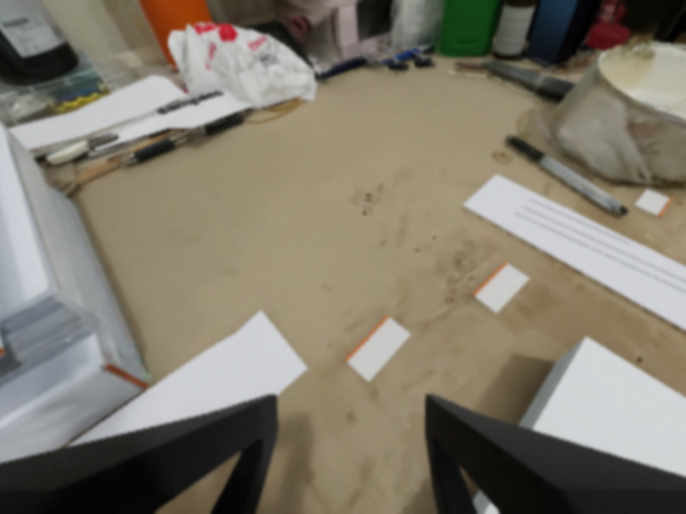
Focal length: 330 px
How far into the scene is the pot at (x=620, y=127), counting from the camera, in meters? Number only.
0.269

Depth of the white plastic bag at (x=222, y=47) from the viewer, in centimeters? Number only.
37.3

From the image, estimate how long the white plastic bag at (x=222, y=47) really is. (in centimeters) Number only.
16.7

